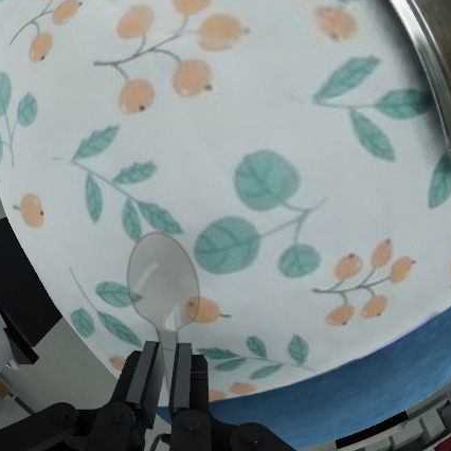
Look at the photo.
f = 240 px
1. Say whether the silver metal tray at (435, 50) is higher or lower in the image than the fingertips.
higher
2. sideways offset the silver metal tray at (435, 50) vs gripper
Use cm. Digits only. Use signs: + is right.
15.0
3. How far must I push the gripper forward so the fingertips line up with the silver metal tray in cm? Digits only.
1.3
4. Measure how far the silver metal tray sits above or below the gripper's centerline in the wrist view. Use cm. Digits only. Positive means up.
16.1
